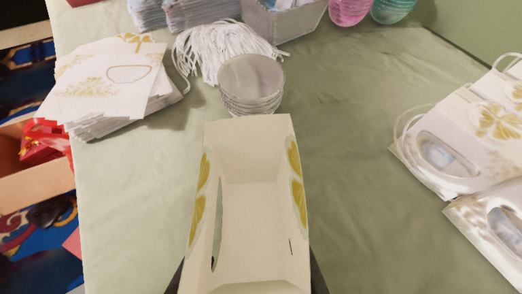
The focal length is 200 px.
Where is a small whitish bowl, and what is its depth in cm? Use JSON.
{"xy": [257, 69], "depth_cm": 27.9}
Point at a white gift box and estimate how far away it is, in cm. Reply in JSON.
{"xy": [231, 148], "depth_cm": 14.5}
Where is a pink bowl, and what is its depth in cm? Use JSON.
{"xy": [358, 13], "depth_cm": 38.1}
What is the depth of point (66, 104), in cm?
26.1
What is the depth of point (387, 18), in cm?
40.3
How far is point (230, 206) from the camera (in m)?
0.201
